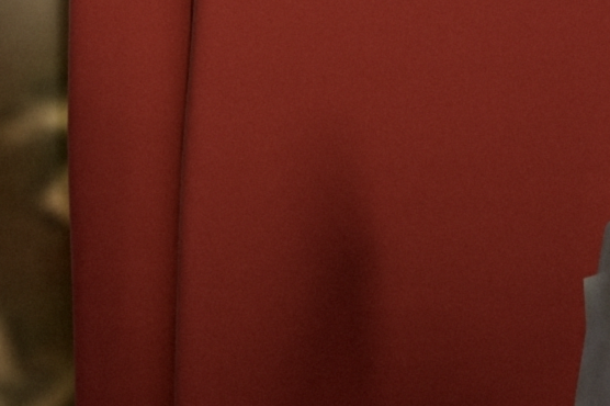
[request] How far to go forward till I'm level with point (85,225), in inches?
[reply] About 2.2 inches.
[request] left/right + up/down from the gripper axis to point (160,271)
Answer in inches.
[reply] The alignment correction needed for point (160,271) in the gripper frame is 0.2 inches left and 0.8 inches down.
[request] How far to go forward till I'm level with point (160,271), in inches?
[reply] About 2.3 inches.
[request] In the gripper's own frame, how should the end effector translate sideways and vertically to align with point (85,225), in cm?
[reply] It's 1.1 centimeters left and 1.6 centimeters down in the gripper's frame.
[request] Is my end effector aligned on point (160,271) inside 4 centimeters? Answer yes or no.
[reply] Yes
